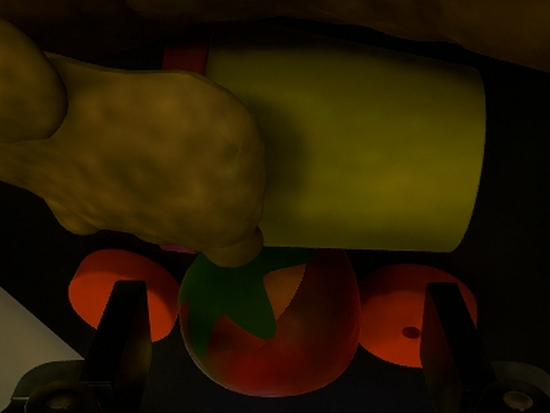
**How should the jaws travel relative to themselves to get to the spot at pixel [424, 399] (cm)?**
4.6cm right / 6.4cm down / 4.2cm forward

**Figure out whether the spot at pixel [46, 257] lies left or right of the hand.**
left

**Check the distance from my fingertips to the spot at pixel [317, 410]. (in cm)**
about 10.0cm

**Would the hand remain short of the spot at pixel [46, 257] following a 2cm forward move along its axis? True or false?**
true

